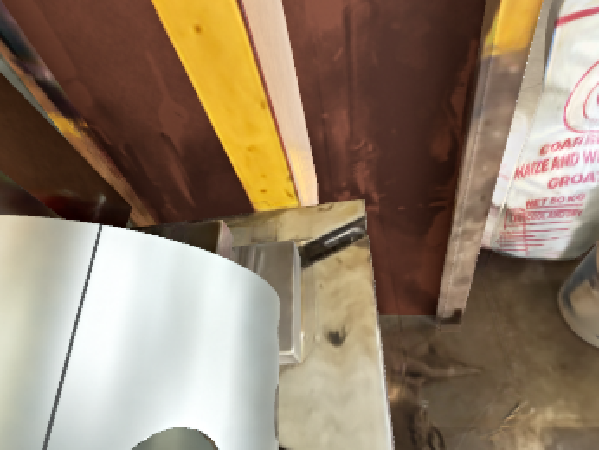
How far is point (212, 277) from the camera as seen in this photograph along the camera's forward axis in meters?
0.072

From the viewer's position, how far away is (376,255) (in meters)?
0.843

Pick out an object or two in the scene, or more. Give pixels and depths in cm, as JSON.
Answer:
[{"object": "silver punched metal cylinder", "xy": [68, 366], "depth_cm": 4.9}]

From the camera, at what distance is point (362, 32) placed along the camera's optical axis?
1.899 ft

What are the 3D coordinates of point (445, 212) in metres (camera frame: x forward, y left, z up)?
(0.744, -0.316, 0.008)

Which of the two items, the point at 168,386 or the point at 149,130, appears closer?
the point at 168,386

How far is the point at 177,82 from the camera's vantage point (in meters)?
0.661

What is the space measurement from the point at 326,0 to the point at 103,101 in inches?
18.42

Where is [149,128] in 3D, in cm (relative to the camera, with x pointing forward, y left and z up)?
(72.4, 32.0, 18.1)

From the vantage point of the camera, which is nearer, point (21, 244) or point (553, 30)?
point (21, 244)

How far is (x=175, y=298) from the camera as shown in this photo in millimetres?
63

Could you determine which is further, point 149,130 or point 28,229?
point 149,130

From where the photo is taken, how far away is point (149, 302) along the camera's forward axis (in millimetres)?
60

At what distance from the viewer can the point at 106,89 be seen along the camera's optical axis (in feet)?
2.254

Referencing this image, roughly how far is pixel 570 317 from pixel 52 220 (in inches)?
44.42

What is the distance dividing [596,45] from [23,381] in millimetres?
829

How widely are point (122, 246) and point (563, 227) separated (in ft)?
3.321

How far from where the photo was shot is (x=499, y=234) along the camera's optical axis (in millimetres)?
945
